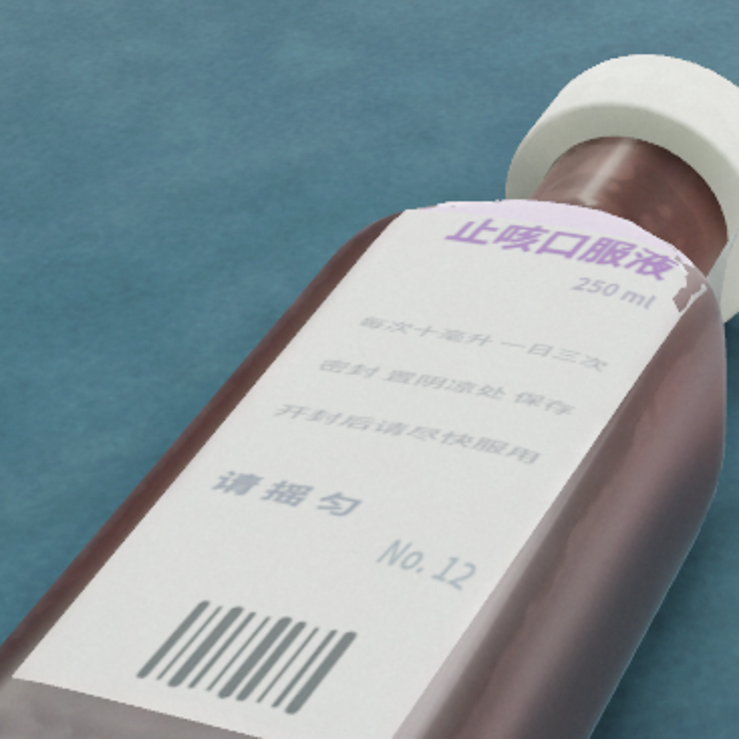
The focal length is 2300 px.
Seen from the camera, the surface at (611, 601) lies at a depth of 269 millimetres.
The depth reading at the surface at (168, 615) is 242 millimetres.
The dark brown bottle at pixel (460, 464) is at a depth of 259 millimetres.
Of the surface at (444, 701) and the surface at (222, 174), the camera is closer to the surface at (444, 701).
